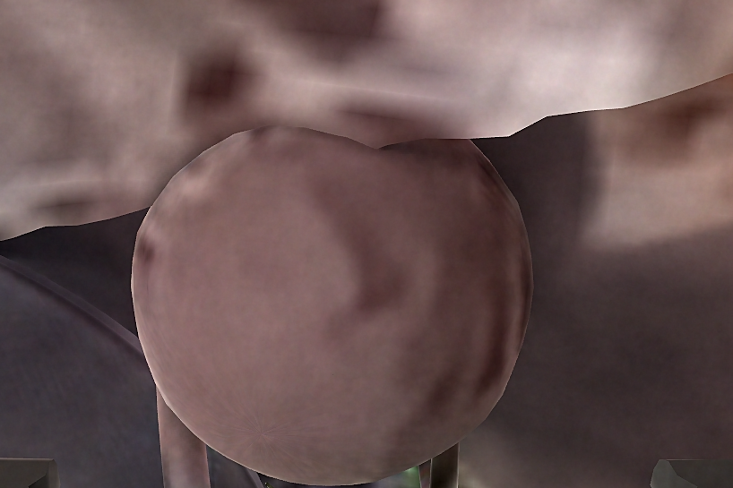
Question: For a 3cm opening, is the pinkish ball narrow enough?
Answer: No.

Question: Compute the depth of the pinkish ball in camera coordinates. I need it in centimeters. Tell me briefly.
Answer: Somewhere near 14.2cm.

